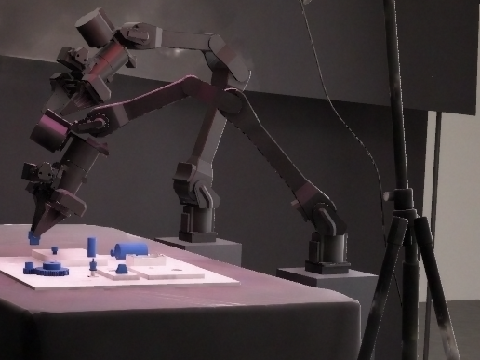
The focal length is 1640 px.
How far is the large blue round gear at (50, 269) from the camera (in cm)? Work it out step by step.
Actual size ≈ 6.1 cm
Edges: (34, 269), (68, 269)
Size in pixels = 68 - 34 = 34 px
Distance from the camera = focal length × actual size / size in pixels = 1640 × 6.1 / 34 = 294.2 cm
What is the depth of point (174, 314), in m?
2.632
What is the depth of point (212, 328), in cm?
266.1
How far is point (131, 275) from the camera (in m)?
2.900
